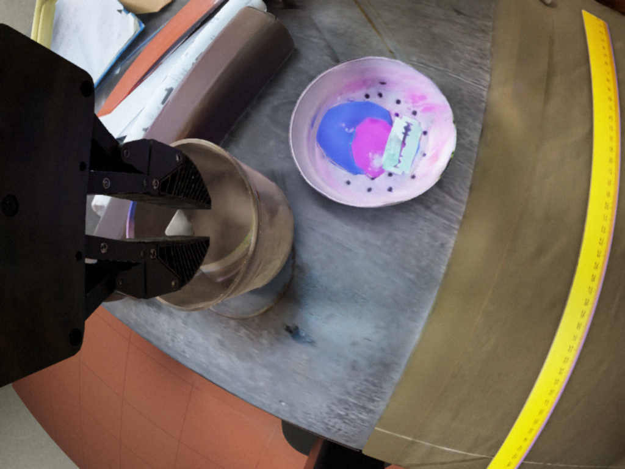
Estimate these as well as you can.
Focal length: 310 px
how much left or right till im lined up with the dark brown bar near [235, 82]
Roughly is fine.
2cm right
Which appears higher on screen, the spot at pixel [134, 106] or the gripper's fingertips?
the spot at pixel [134, 106]
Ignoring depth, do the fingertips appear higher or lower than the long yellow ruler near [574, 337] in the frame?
higher
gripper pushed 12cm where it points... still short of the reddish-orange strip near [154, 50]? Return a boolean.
false
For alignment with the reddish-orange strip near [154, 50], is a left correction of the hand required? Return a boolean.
true
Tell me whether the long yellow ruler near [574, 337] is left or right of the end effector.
right
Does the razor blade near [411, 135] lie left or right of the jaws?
right
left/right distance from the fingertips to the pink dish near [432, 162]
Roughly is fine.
16cm right
